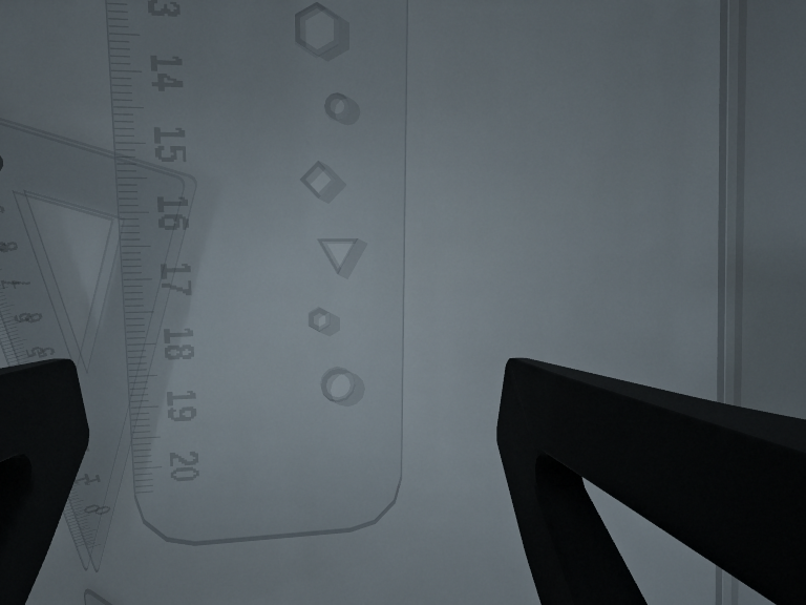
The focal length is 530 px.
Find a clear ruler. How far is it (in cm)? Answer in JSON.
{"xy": [206, 290], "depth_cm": 8.2}
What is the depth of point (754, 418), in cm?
3.8
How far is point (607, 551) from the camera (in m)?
0.059
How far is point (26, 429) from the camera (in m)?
0.064
